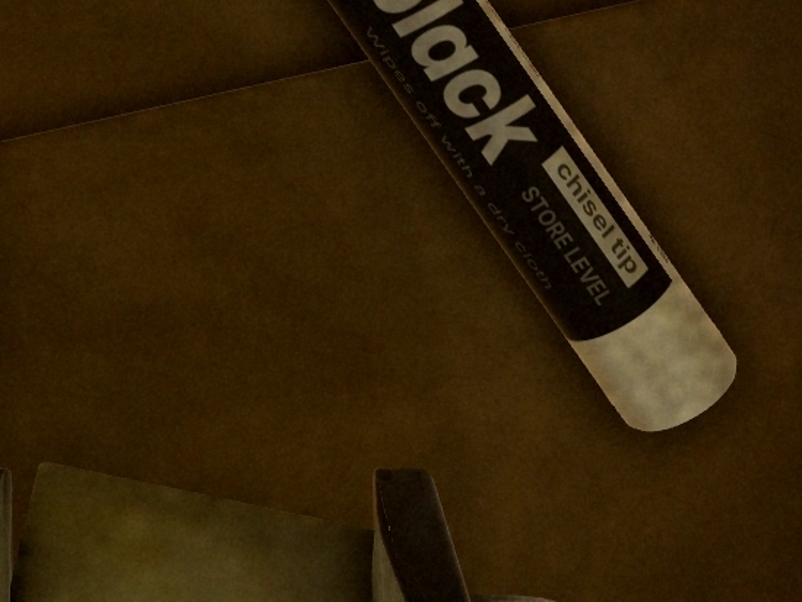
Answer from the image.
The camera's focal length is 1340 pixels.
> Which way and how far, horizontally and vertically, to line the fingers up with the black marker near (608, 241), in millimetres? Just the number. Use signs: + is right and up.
+56, +30
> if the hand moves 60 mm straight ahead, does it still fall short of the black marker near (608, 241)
No
